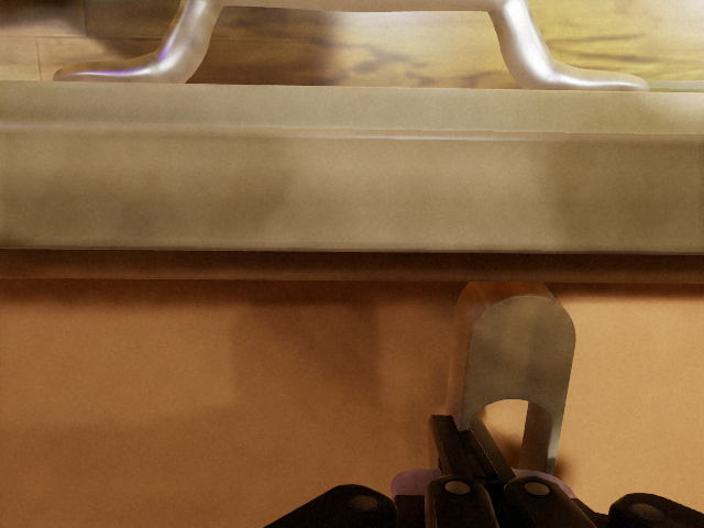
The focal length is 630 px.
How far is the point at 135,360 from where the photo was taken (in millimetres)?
198

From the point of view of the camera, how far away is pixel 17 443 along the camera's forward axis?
20.4cm

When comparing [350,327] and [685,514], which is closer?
[685,514]

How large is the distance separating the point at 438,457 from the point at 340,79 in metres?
0.79

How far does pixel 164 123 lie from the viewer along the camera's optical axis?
70mm

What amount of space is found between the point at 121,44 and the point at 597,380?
0.83m

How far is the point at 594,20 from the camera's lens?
2.830 feet

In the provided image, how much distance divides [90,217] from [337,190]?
28 mm

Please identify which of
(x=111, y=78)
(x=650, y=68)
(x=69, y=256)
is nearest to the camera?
(x=69, y=256)

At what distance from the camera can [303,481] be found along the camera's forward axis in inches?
8.32

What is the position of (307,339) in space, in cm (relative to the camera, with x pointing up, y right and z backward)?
(-2.4, -1.4, -19.8)

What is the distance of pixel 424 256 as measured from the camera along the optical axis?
0.10 meters

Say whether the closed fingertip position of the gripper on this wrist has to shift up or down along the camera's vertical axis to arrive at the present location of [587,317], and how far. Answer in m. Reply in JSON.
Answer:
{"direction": "up", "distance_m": 0.031}

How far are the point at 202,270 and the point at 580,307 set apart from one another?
0.440ft

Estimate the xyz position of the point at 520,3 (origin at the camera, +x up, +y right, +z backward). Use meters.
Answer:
(0.054, 0.035, -0.130)

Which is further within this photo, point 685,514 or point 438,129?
point 685,514

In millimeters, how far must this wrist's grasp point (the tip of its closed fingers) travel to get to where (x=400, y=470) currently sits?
53

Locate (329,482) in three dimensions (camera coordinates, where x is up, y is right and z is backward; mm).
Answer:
(-73, -8, -212)

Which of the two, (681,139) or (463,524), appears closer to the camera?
(681,139)

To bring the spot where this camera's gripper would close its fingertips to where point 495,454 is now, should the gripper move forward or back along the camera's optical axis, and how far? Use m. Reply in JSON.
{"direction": "back", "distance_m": 0.026}

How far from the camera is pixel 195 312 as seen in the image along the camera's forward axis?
19.4 centimetres

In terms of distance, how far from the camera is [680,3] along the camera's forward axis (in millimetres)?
860

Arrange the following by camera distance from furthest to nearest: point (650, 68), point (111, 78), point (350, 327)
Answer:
point (650, 68)
point (350, 327)
point (111, 78)

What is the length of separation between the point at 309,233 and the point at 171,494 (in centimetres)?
16.9

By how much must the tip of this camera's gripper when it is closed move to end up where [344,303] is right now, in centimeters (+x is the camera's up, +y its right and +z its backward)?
(3.6, -2.8, -3.1)

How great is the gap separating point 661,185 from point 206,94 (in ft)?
0.18

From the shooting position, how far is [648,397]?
0.21m
